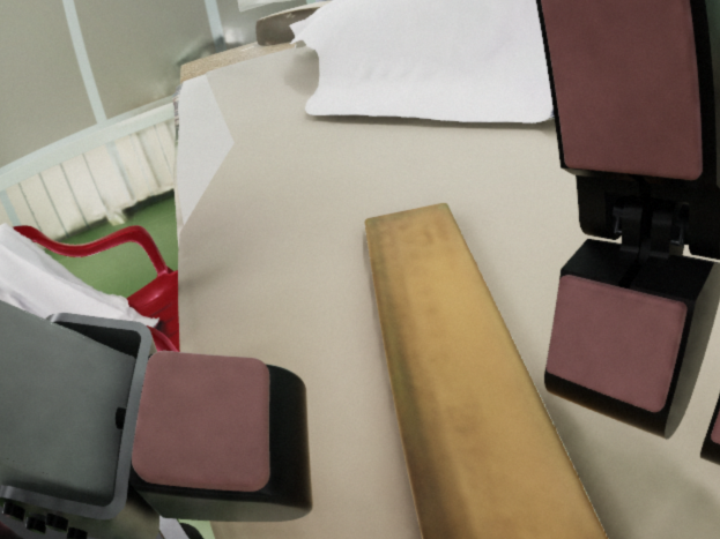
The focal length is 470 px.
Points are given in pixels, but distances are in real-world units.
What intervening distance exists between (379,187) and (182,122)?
0.992 feet

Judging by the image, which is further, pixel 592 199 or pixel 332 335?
pixel 332 335

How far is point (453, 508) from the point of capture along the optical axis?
8.9 centimetres

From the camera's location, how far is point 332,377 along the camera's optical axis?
0.135 meters

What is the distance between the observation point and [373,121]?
312mm

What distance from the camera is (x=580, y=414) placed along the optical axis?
0.104 metres

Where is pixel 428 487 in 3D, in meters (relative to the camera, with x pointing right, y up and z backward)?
(0.013, -0.048, -0.094)

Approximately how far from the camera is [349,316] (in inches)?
6.12

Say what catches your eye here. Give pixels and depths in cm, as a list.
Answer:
- long wooden ruler (479,526): 8.4 cm

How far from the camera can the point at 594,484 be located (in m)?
0.089

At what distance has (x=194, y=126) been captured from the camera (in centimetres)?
41.1

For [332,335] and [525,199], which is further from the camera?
[525,199]

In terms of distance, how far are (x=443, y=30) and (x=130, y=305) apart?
3.713 feet

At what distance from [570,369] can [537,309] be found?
6.5 cm

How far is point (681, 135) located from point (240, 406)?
0.075 meters

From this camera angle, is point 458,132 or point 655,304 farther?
point 458,132

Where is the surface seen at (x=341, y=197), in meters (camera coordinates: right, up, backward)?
(-0.009, 0.034, -0.226)

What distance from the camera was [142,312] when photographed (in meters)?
1.132
